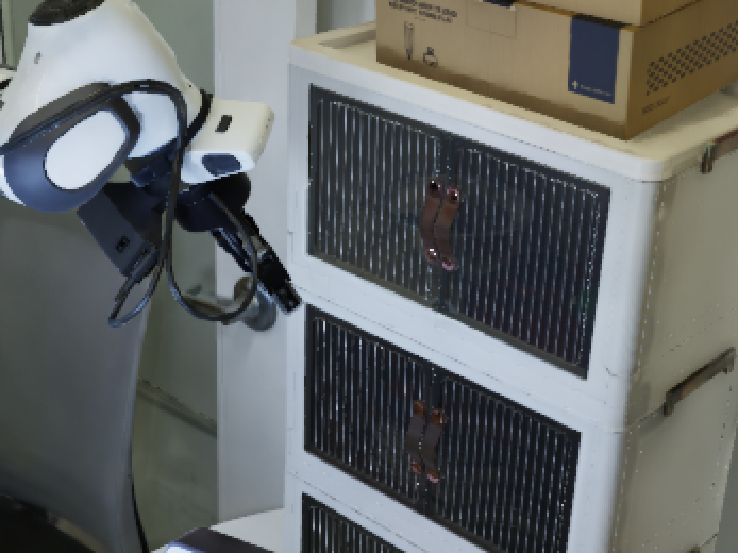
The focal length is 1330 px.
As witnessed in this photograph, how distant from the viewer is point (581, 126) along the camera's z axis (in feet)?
4.135

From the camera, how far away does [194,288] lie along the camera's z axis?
2141 millimetres

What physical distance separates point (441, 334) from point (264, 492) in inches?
36.25

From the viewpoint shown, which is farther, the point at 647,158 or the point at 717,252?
the point at 717,252

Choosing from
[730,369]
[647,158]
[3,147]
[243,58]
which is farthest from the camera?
[243,58]

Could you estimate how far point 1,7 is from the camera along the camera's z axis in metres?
2.377

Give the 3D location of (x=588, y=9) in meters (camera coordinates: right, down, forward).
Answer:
(0.203, -0.248, 1.218)

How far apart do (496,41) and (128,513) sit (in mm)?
1198

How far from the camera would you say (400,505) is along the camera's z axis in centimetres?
154.8

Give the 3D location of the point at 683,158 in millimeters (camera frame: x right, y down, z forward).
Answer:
(287, -108, 1195)

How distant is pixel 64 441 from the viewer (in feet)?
7.510

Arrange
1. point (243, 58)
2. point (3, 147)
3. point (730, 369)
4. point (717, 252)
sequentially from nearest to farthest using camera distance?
point (3, 147) < point (717, 252) < point (730, 369) < point (243, 58)

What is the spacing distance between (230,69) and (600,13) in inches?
34.48

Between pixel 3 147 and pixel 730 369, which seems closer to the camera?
pixel 3 147

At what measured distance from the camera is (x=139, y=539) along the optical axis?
2.237 metres

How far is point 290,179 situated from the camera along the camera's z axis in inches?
59.20

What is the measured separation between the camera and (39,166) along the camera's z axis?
101.5cm

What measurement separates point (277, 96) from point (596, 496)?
0.848m

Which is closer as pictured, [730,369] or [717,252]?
[717,252]

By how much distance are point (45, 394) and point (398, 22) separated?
118.9 centimetres

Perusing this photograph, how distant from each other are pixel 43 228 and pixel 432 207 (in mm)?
1085

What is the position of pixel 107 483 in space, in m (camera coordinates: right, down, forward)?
(-0.422, 0.336, 2.180)

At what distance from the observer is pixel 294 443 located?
165.1 cm
